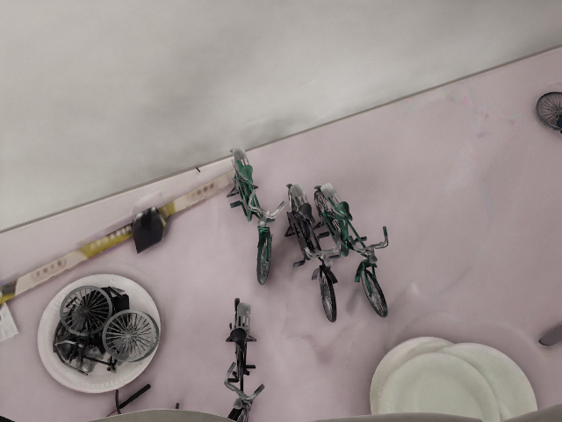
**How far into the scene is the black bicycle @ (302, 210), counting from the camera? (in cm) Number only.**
89

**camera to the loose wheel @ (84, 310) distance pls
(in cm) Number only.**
91

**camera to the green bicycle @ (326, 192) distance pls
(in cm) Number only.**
91

